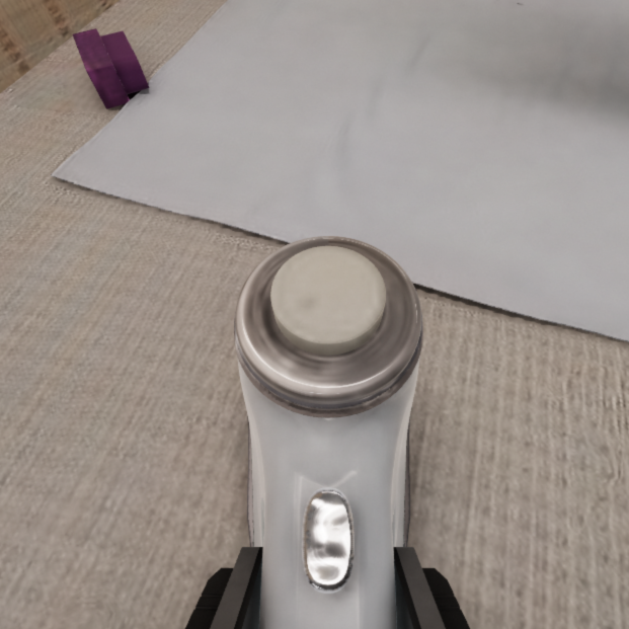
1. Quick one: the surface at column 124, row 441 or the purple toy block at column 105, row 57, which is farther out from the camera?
purple toy block at column 105, row 57
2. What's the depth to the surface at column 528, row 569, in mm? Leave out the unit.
162
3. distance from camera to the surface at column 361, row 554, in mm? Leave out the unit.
96
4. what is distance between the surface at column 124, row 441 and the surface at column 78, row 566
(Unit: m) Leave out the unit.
0.049
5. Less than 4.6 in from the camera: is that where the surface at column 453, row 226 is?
no
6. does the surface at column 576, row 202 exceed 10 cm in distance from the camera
yes
